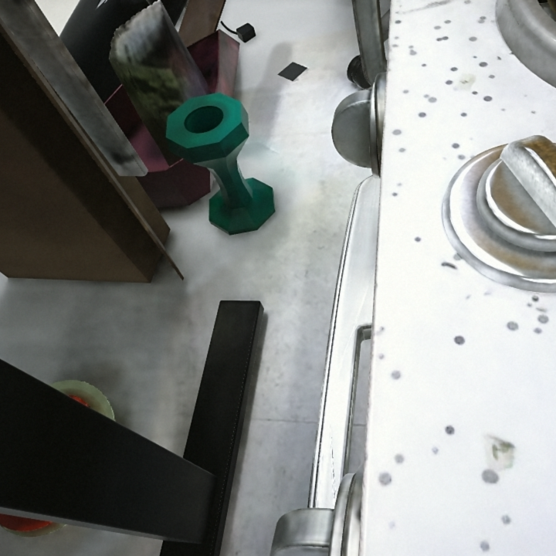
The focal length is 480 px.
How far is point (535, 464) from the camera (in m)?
0.106
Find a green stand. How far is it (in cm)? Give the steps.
Position in the image: (215, 116)
Edge pixels: (196, 97), (242, 233)
Span in the image = sqrt((242 - 196)^2 + (233 - 97)^2) = 144 px
True span: about 24.4 cm
Depth = focal length * true span / span in the image = 480 * 24.4 / 144 = 81.3 cm
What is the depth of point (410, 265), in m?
0.139
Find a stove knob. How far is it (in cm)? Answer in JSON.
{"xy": [541, 211], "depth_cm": 12.9}
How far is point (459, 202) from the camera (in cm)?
14.1
